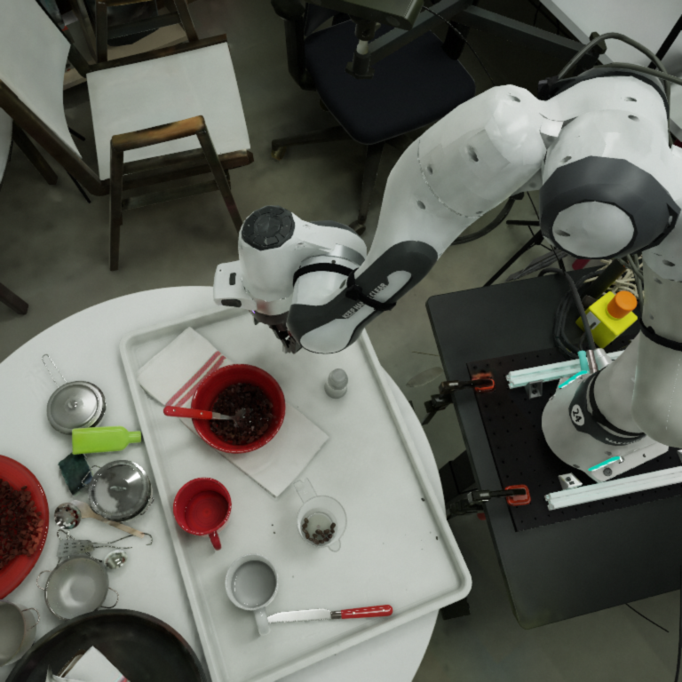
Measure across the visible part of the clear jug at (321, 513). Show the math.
Actual span ≈ 8.0 cm
Opposite edges: (296, 516), (345, 512)
Span in the image = √((345 - 296)² + (516 - 512)²) = 49 px
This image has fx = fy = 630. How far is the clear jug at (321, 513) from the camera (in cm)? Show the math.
Depth = focal length × actual span / span in the image = 630 × 8.0 / 49 = 102.9 cm
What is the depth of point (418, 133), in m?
2.415
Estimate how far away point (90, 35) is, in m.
2.098
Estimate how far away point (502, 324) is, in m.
1.220
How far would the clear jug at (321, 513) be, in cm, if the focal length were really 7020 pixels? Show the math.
Depth = focal length × actual span / span in the image = 7020 × 8.0 / 49 = 1146.1 cm
